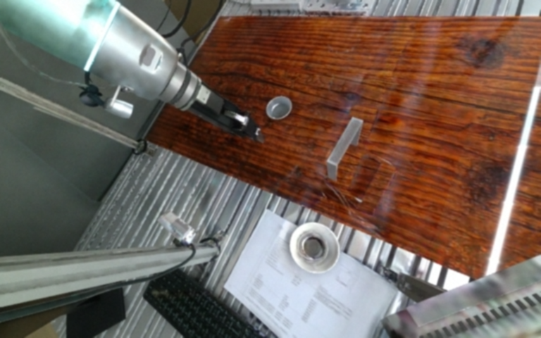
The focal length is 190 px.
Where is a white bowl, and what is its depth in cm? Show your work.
Position in the image: (332, 254)
Endpoints: (290, 247), (339, 247)
Size in pixels = 339 − 290 = 49 px
Real size ≈ 10.1 cm
Distance from the camera = focal length × real size / size in pixels = 190 × 10.1 / 49 = 39.2 cm
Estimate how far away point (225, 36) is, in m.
0.759
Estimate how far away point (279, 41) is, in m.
0.660
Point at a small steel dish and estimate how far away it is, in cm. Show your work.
Position in the image: (308, 248)
Endpoints: (301, 258), (323, 236)
Size in pixels = √((323 − 301)² + (258 − 236)²) = 31 px
Real size ≈ 6.5 cm
Distance from the camera = focal length × real size / size in pixels = 190 × 6.5 / 31 = 39.8 cm
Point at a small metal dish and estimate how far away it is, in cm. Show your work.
Position in the image: (283, 105)
Endpoints: (266, 108), (291, 108)
Size in pixels = 291 − 266 = 25 px
Real size ≈ 7.4 cm
Distance from the camera = focal length × real size / size in pixels = 190 × 7.4 / 25 = 56.2 cm
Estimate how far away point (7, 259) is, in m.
0.183
